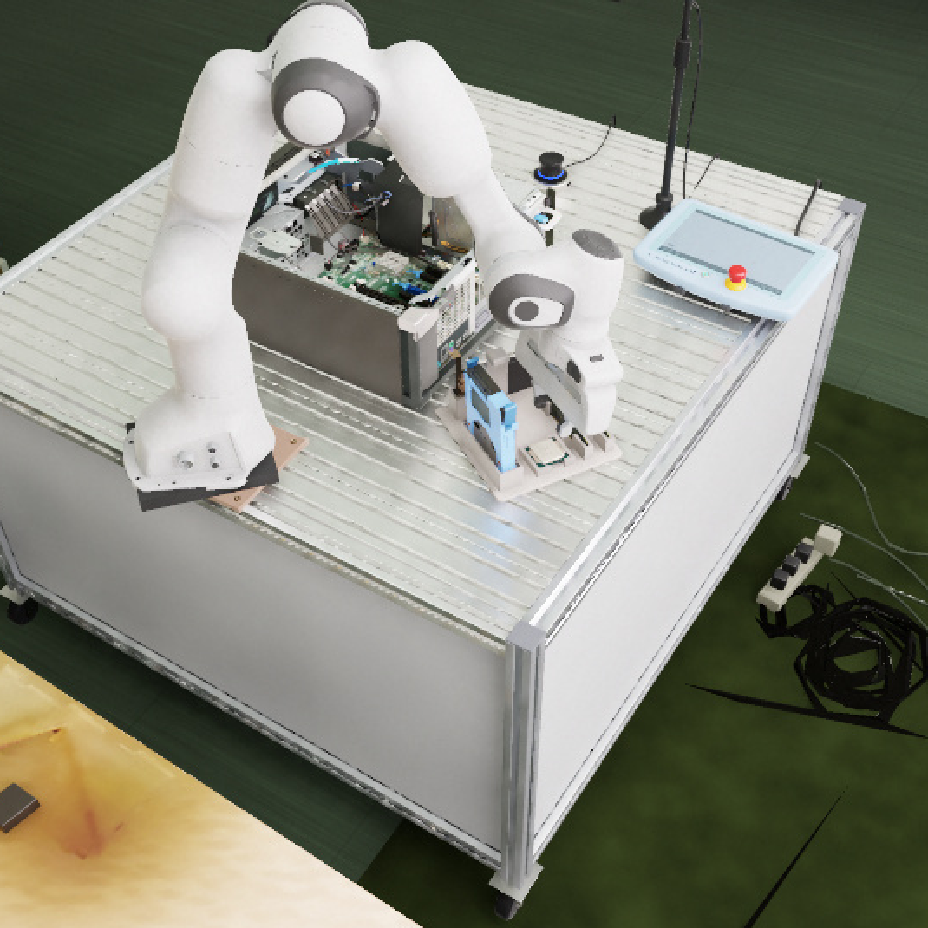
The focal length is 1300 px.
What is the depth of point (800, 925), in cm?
219.8
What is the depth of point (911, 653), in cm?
257.1
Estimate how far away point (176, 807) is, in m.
1.592
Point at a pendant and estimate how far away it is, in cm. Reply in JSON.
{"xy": [724, 266], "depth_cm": 216.6}
